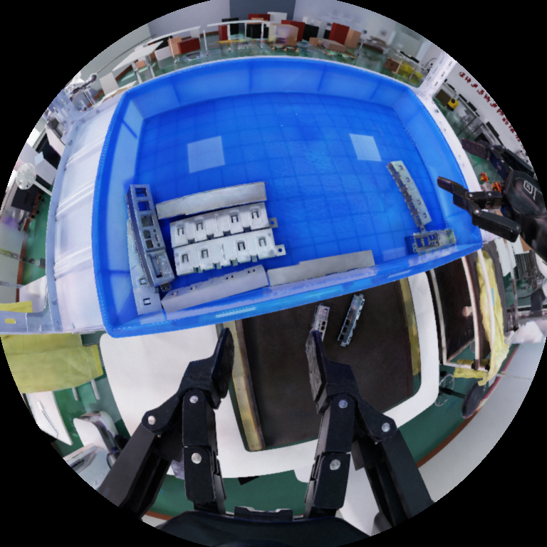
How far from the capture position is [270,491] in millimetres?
854

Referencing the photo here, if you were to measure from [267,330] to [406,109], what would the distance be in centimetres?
61.1

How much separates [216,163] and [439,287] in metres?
1.379

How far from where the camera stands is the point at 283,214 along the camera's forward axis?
224 millimetres

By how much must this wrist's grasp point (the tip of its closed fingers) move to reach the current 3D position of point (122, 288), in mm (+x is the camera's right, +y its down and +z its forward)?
(-165, -23, 53)

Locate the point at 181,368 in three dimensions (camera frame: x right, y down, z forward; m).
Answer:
(-0.262, 0.270, 0.461)

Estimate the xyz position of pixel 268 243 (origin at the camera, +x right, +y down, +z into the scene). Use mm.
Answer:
(-6, -32, 206)

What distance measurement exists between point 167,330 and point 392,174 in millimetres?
367

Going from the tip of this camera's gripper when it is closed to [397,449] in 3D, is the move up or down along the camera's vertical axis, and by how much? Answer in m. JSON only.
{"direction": "down", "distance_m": 0.027}

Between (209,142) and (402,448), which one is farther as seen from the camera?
(209,142)

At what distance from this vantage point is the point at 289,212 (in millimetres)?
225

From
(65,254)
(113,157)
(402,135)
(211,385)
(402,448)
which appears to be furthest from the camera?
(402,135)

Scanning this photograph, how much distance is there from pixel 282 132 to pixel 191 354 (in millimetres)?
549

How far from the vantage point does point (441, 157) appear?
213 mm

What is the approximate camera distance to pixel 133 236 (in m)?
0.178

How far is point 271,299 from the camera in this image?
149 millimetres

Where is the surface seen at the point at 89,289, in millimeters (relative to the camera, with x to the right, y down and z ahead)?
(-279, 24, 198)

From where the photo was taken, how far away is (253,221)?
0.673 ft

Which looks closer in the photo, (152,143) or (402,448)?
(402,448)

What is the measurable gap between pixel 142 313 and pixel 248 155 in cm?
23.6

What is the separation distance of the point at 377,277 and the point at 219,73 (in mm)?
351

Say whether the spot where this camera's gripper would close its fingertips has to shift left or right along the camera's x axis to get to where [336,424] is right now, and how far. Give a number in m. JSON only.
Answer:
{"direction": "right", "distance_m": 0.025}

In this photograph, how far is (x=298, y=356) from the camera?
17.83 inches

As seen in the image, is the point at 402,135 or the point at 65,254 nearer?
the point at 65,254

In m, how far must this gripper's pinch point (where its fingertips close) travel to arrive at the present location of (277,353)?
0.373

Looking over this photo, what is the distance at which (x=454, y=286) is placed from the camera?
0.948 m

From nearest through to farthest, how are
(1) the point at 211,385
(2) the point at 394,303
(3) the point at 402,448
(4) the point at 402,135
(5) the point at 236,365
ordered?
(3) the point at 402,448
(1) the point at 211,385
(4) the point at 402,135
(5) the point at 236,365
(2) the point at 394,303
